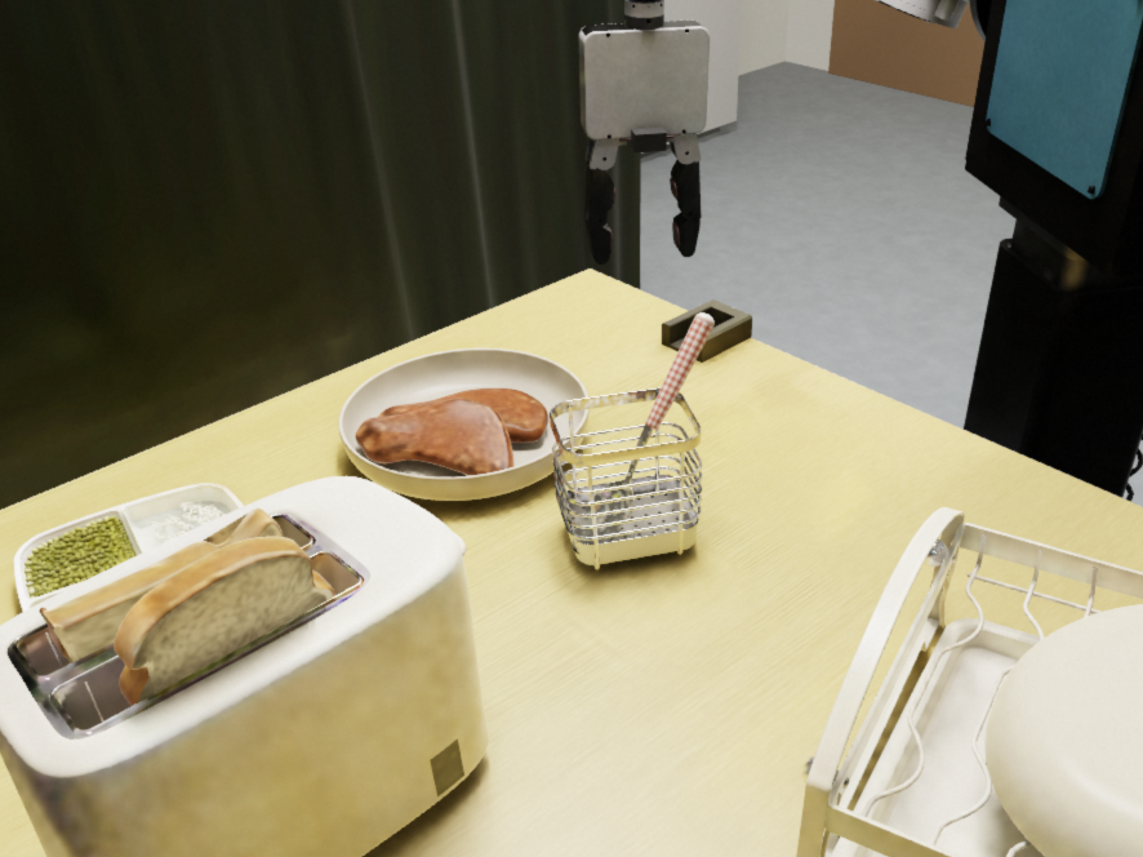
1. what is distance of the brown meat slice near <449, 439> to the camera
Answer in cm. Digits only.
90.1
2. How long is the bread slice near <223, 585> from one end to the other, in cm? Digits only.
9.0
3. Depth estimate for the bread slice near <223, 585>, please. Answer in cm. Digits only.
48.1
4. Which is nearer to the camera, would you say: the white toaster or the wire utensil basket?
white toaster
